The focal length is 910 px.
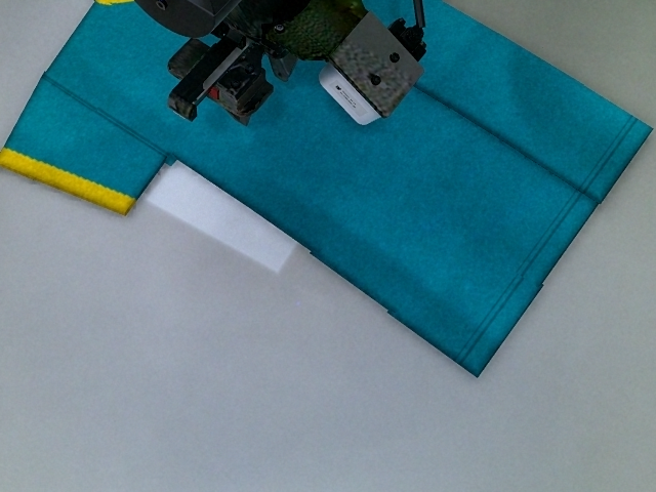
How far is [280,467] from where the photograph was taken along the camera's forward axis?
568mm

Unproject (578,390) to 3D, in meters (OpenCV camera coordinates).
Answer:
(0.169, 0.097, 0.609)

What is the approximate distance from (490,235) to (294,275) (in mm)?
144

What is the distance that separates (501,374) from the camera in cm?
60.9

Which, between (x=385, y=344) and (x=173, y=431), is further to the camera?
(x=385, y=344)

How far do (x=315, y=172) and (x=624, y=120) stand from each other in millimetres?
247

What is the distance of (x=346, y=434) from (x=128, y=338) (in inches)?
6.16

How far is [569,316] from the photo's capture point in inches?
24.92

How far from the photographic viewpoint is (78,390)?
579mm

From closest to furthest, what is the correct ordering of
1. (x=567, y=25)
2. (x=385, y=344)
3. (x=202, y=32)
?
(x=202, y=32)
(x=385, y=344)
(x=567, y=25)

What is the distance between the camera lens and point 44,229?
24.68 inches

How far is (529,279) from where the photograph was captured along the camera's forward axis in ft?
2.09

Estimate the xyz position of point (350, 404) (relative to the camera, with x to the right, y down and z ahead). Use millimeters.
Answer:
(14, 103, 591)

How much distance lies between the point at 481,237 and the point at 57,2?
1.243ft

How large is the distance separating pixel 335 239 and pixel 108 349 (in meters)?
0.17

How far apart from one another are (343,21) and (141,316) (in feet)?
0.78

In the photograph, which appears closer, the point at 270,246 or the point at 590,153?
the point at 270,246

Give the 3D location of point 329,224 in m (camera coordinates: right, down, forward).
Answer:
(0.001, -0.015, 0.642)

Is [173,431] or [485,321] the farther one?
[485,321]

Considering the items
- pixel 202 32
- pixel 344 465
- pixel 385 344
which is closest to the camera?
pixel 202 32

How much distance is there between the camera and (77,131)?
658 mm

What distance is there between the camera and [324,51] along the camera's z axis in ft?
1.64

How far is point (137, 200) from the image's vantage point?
64.3 centimetres
